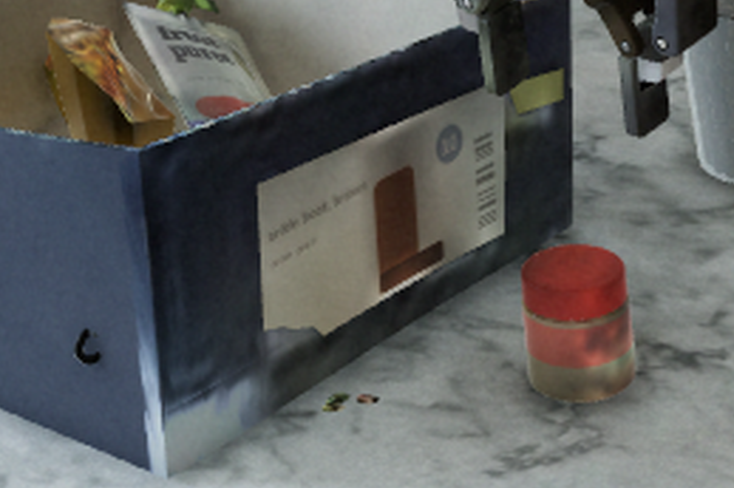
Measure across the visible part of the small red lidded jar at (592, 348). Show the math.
Physical span ~ 4.4 cm
Opposite edges: (527, 354), (634, 345)
Span in pixels = sqrt((634 - 527)**2 + (354 - 345)**2) = 107 px
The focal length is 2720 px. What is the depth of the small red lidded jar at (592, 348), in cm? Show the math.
Distance from the camera = focal length * physical span / span in pixels = 2720 * 4.4 / 107 = 111.9 cm
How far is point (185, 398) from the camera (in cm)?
109.2
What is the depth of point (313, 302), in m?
1.14
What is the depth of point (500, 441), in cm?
110.4
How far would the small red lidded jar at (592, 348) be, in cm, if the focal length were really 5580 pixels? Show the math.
Distance from the camera = focal length * physical span / span in pixels = 5580 * 4.4 / 107 = 229.5 cm
